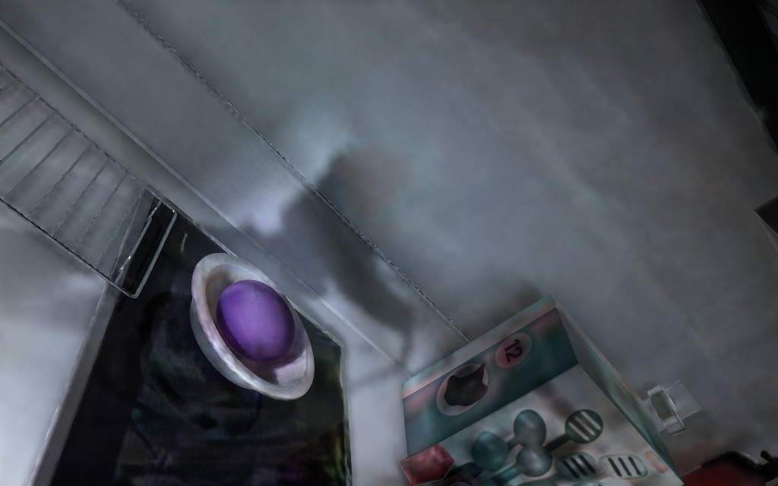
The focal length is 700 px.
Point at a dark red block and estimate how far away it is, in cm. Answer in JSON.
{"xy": [424, 471], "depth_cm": 80.1}
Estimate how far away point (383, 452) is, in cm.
81.0
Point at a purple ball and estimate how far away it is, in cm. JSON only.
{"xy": [245, 324], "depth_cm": 63.5}
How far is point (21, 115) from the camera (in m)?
0.627
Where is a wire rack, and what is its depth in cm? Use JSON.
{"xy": [27, 217], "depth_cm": 53.5}
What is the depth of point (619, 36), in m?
0.757
